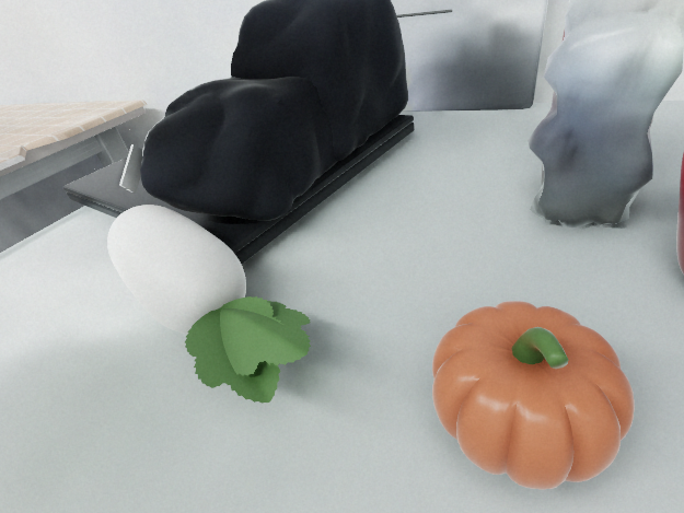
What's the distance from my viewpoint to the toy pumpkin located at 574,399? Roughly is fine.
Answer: 11cm
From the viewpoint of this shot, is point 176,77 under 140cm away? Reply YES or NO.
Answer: YES
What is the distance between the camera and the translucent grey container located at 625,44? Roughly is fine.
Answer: 17cm
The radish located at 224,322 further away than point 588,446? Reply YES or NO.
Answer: YES
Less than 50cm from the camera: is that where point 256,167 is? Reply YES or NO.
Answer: YES
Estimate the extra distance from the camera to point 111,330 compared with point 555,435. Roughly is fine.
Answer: 13cm
